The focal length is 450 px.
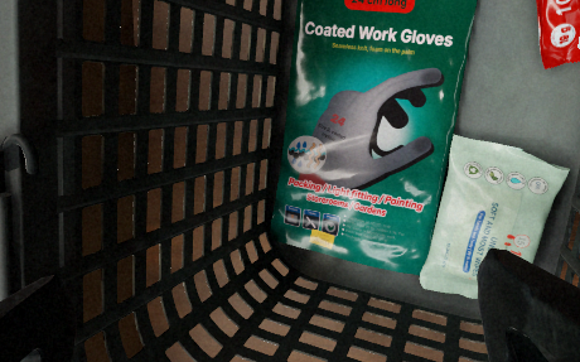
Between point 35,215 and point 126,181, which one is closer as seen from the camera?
point 35,215

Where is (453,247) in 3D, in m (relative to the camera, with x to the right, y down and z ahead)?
(0.123, 0.050, 0.346)

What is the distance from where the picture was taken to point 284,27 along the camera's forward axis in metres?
0.37

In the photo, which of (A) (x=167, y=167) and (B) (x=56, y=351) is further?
(A) (x=167, y=167)

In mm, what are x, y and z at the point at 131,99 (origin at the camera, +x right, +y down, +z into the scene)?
(-173, -90, 481)

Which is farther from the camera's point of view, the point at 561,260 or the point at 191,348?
the point at 561,260

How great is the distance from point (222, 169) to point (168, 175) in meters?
0.06

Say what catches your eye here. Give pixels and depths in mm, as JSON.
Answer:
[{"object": "grey plastic basket", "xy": [19, 215], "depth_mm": 193}, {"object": "wet wipes pack", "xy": [482, 189], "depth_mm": 332}]

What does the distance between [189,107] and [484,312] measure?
0.23 meters

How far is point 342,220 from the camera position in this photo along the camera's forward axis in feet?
1.25

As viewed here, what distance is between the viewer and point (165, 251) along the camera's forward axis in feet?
0.94

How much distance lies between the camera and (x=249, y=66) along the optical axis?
334 mm

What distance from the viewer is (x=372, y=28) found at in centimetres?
34.7

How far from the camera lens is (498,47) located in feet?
1.09

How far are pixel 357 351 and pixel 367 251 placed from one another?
0.421ft

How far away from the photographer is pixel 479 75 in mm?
341

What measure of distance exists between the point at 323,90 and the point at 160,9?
0.22 m

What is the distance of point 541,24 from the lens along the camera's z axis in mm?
312
